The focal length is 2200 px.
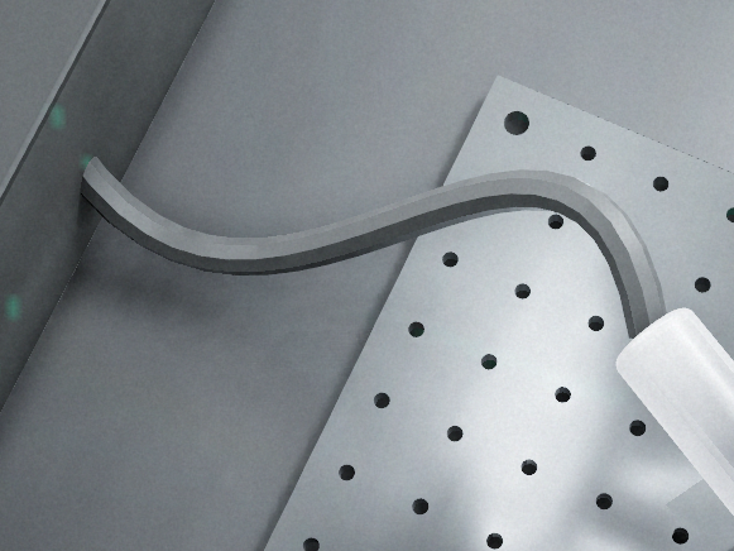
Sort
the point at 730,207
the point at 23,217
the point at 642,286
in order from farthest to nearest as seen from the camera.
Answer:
the point at 730,207 > the point at 23,217 > the point at 642,286

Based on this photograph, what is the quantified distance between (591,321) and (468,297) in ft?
0.132

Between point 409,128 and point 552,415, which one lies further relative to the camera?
point 409,128

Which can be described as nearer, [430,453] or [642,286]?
[642,286]

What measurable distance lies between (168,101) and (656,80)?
0.163 meters

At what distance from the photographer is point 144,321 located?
0.720 meters

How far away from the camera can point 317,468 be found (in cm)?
68.9

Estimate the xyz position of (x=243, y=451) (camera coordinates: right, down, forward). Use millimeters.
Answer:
(-40, 56, 705)

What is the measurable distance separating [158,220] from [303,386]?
7.1 cm

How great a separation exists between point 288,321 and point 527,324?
7.9 centimetres

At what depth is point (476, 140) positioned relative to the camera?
0.715 meters

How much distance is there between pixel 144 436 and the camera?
0.709 meters

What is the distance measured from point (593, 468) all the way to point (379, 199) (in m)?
0.116

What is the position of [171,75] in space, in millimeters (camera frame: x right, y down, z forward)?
(-65, -67, 735)

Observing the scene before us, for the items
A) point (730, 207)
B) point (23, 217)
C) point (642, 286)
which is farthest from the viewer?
point (730, 207)

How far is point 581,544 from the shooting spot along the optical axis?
2.217 feet

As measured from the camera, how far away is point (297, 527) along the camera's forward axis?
68.4 centimetres

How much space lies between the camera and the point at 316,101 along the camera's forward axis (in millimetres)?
737

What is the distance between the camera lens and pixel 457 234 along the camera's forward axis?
70.7 centimetres

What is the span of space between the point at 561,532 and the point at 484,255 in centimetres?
9.2

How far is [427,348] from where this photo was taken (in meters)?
0.697

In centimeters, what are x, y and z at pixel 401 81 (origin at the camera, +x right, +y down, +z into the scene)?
(1.1, -6.5, 73.7)

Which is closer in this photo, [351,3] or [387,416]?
[387,416]
